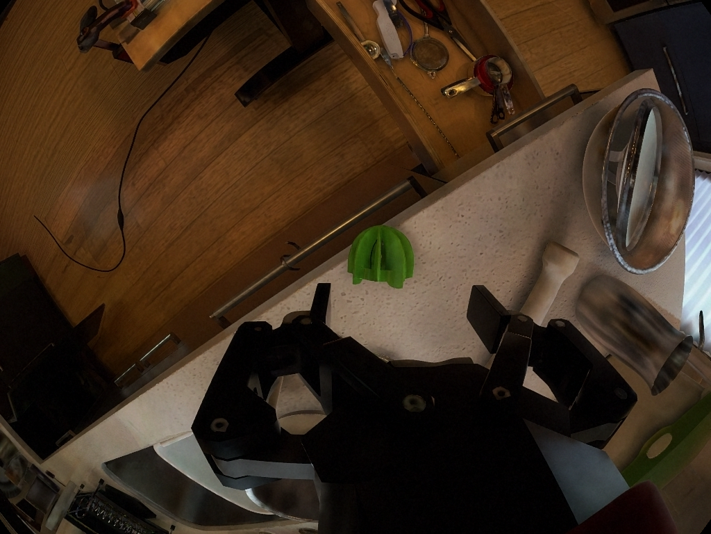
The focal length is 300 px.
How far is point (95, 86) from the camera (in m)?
0.891
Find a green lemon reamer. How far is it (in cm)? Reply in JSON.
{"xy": [392, 267], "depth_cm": 24.9}
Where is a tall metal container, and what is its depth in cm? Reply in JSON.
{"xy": [666, 355], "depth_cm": 17.0}
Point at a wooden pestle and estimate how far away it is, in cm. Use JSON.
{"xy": [537, 302], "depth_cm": 28.2}
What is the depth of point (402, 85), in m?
0.489
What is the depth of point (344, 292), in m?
0.305
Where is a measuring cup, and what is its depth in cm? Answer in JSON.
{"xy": [496, 75], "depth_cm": 45.5}
